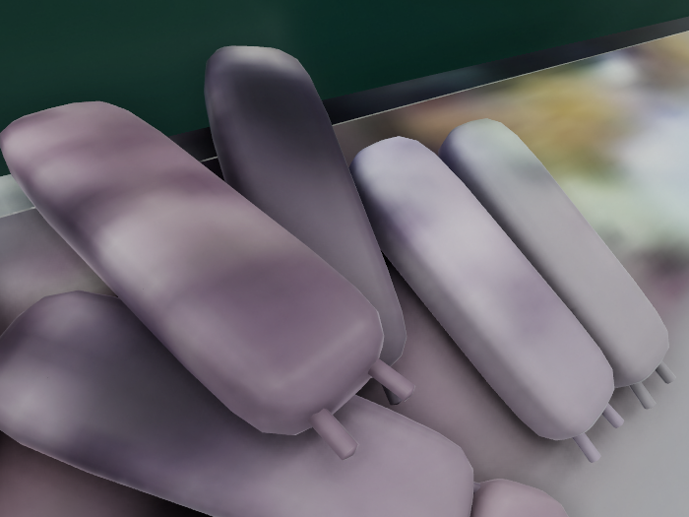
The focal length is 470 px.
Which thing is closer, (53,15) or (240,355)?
(240,355)

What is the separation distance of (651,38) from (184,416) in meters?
0.30

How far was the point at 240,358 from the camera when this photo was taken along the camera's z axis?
0.07m

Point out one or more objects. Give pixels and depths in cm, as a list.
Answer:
- mauve rounded capsule (84,177): 9.4 cm

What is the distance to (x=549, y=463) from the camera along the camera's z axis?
0.380 ft

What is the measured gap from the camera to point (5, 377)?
0.264ft

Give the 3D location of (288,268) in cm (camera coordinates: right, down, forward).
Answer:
(-0.9, 0.2, 8.2)

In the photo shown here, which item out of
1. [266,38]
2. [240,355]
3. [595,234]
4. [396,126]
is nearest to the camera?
[240,355]

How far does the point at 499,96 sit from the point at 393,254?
0.319 ft

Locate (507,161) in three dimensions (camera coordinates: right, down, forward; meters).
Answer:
(0.049, -0.029, 0.137)

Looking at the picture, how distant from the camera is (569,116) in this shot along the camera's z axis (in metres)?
0.19

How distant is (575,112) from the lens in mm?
191

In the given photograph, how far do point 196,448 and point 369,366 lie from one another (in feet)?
0.11

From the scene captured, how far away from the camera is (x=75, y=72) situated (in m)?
0.16

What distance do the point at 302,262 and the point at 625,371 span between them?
0.10 metres

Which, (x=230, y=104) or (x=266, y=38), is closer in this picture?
(x=230, y=104)

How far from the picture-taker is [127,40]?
16.8cm

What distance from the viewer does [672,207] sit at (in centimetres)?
18.3
